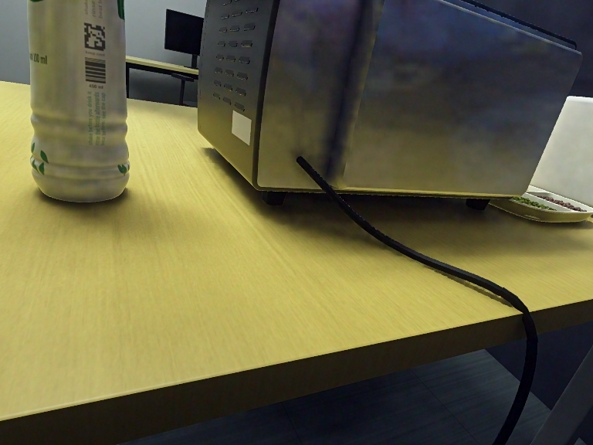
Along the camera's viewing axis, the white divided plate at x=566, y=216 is 46.3 cm out.
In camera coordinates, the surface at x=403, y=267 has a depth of 26.3 cm.
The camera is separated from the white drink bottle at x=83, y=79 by 22.8 cm.
